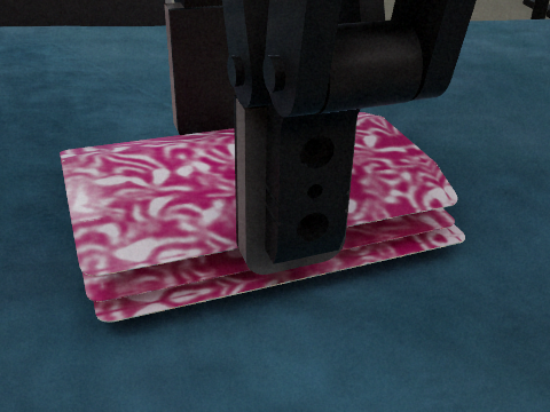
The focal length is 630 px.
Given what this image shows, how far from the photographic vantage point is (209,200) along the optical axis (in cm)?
13.9

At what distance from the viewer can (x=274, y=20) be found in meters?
0.084

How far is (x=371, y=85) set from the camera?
3.33 inches

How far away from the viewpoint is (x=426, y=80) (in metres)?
0.087

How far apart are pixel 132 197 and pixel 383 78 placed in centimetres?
7.3

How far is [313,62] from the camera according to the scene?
7.8cm

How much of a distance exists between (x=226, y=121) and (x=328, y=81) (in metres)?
0.098

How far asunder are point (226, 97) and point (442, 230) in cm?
6.8

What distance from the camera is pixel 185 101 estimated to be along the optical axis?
0.169m

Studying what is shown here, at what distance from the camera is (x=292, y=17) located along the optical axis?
0.077 meters

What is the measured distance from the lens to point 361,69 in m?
0.083

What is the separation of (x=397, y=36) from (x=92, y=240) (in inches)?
2.96

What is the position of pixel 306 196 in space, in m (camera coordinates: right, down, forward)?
(0.006, -0.002, 0.114)

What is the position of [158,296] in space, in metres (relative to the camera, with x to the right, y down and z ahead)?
(-0.024, 0.019, 0.132)

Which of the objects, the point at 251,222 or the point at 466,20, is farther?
the point at 251,222

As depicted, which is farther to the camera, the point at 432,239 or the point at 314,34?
the point at 432,239

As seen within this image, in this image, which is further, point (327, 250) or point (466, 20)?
point (327, 250)

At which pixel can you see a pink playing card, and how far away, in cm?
(128, 224), 13.2 cm
